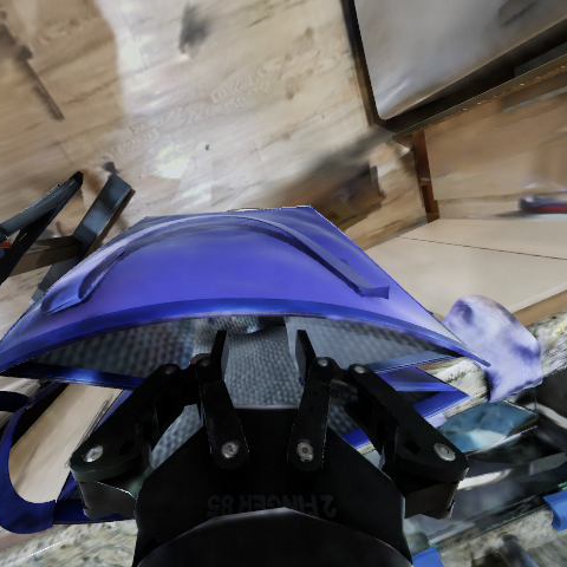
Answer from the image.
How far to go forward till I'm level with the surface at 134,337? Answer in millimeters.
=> 10 mm from the fingertips.
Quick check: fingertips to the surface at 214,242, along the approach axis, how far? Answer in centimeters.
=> Close to 8.1 cm.
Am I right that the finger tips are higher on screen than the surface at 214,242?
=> No.
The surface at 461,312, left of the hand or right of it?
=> Easy: right.
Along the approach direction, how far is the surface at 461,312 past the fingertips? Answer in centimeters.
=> Roughly 23.0 cm ahead of the tips.
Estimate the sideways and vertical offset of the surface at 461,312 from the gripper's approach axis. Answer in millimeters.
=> It's 358 mm to the right and 85 mm down.
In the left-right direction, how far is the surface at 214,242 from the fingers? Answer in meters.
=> That's 0.045 m to the left.
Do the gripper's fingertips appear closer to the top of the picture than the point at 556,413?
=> Yes.
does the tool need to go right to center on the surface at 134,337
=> no
